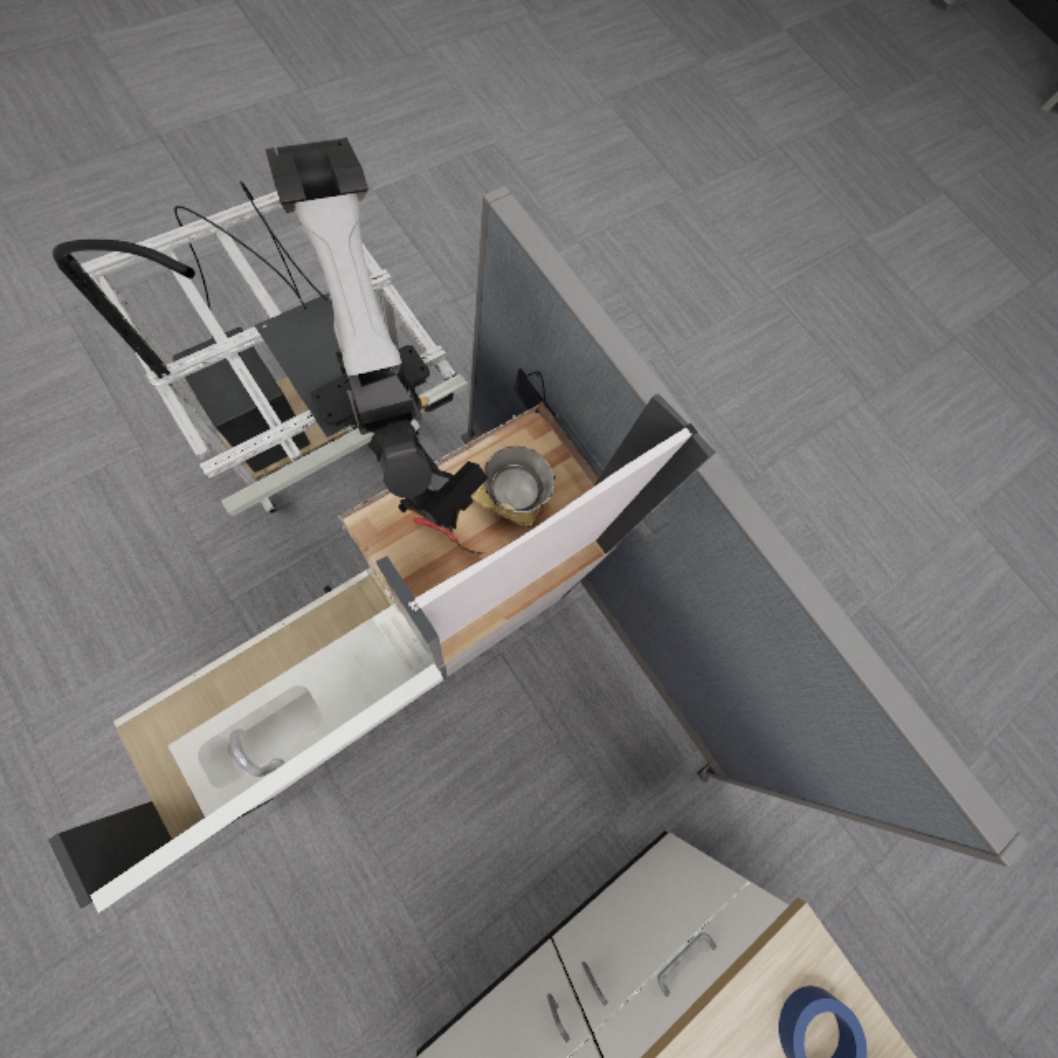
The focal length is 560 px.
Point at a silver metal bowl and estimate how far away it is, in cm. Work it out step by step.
Pixel: (509, 481)
Endpoints: (518, 446), (518, 514)
Apparent size = 514 − 446 = 68 px
Actual size ≈ 11.6 cm
Distance = focal length × actual size / apparent size = 560 × 11.6 / 68 = 95.5 cm
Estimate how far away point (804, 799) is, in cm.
104.2
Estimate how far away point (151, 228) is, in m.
1.709
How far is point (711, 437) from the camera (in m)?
1.761
